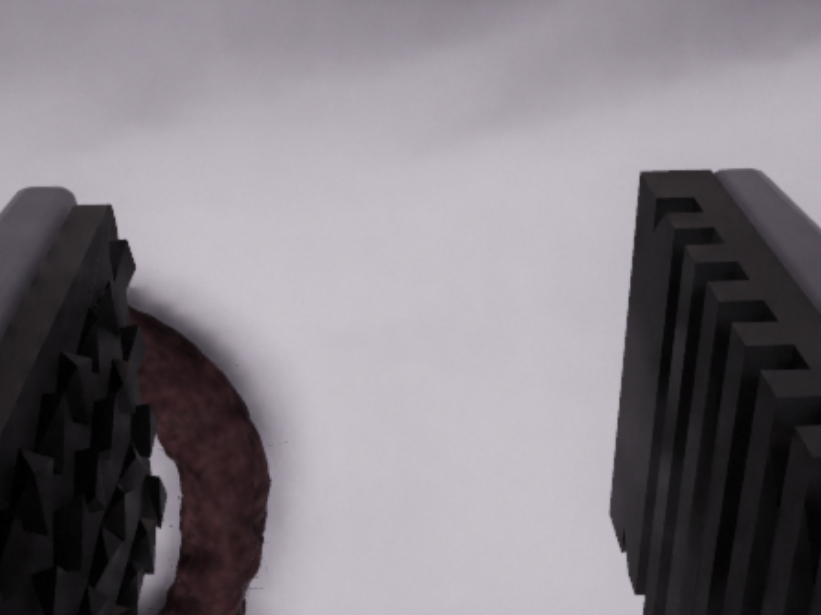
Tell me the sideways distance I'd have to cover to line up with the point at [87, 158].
0.029 meters to the left, approximately.
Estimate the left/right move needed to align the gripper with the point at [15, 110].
It's 0.036 meters to the left.
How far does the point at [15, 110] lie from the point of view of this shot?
0.115 meters, roughly.
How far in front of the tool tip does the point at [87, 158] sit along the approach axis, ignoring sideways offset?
0.050 meters from the fingertips.
